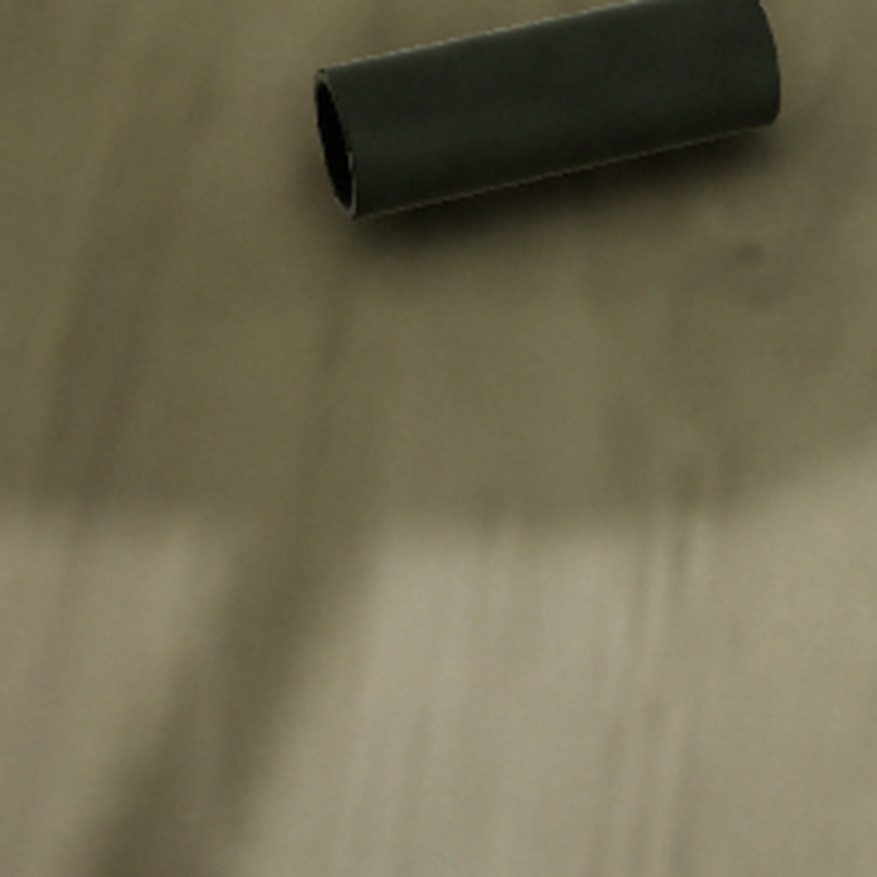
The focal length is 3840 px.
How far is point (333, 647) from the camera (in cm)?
46.2
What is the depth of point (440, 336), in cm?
50.3
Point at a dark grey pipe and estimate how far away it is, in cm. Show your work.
Position in the image: (378, 115)
Opposite edges: (321, 147), (776, 46)
Span in the image = √((776 - 321)² + (147 - 46)²) = 466 px
Physical span ≈ 6.3 cm
Distance = focal length × physical span / span in the image = 3840 × 6.3 / 466 = 51.9 cm
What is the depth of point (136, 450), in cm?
48.4
